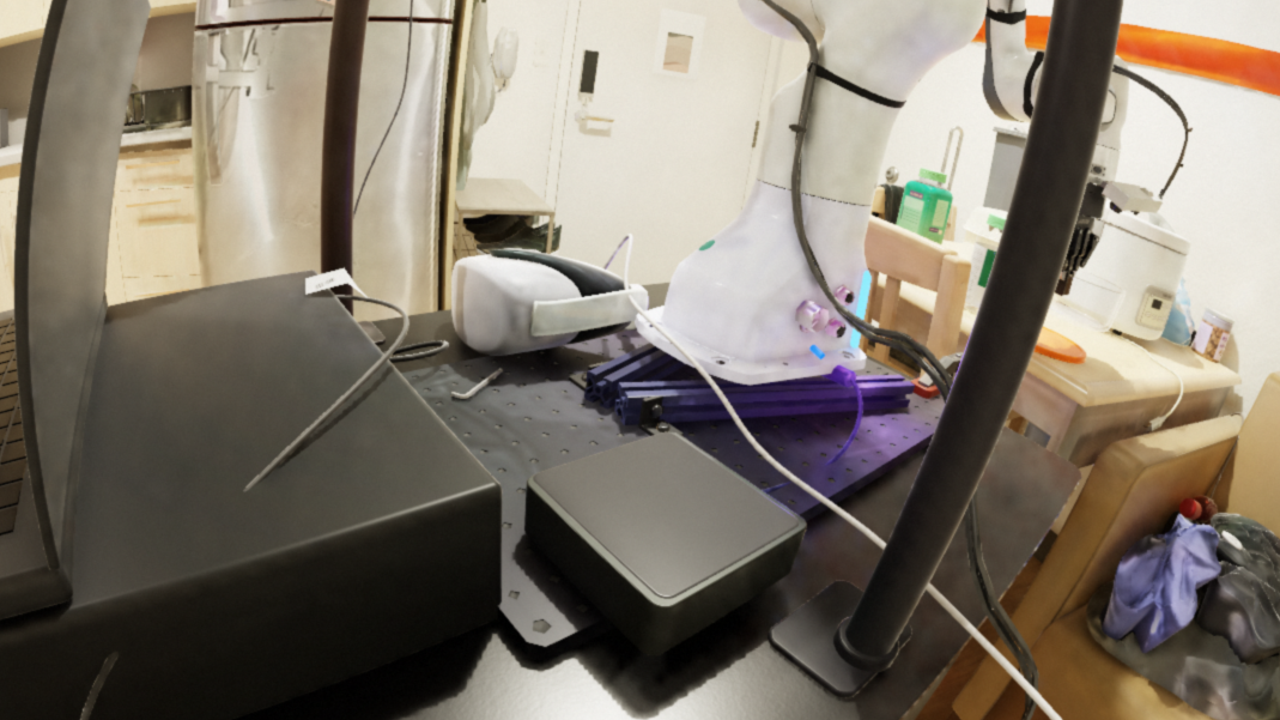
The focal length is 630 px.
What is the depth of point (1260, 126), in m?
0.873
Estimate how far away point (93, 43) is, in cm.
13.8
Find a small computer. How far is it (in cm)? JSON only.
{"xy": [626, 544], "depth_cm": 30.2}
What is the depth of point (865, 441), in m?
0.517
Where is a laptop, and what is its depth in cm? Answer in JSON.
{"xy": [4, 520], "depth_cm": 14.6}
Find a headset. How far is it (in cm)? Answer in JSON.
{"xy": [520, 290], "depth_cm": 50.6}
